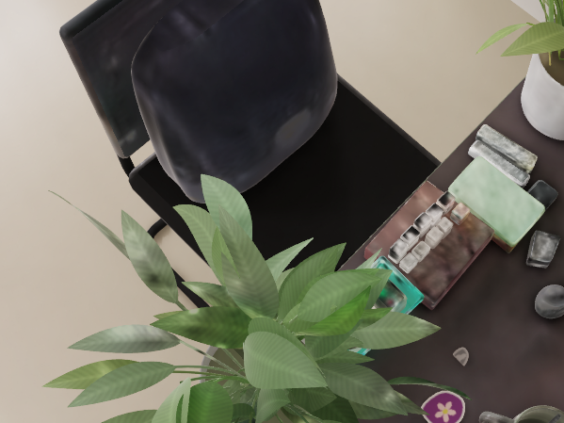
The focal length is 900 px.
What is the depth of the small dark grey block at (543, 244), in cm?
141.4
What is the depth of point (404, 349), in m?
1.366
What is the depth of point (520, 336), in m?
1.379
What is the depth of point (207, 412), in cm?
88.1
